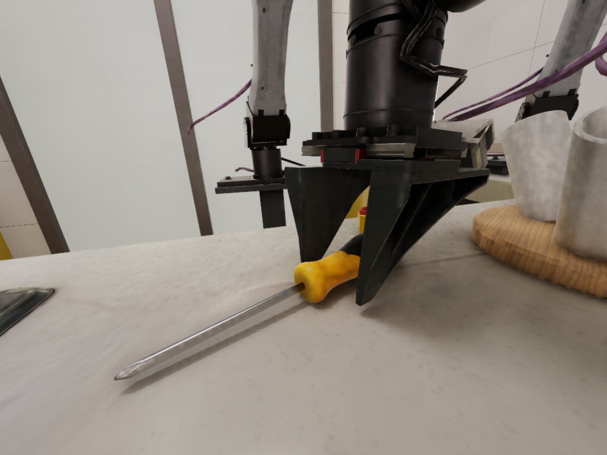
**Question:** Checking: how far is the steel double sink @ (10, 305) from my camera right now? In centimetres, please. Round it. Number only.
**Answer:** 18

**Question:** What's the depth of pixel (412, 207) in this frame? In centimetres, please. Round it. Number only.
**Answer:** 14

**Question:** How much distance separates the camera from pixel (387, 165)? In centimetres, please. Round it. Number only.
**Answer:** 12

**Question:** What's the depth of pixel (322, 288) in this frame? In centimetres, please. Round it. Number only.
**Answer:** 16

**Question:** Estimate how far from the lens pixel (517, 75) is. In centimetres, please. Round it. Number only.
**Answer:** 102

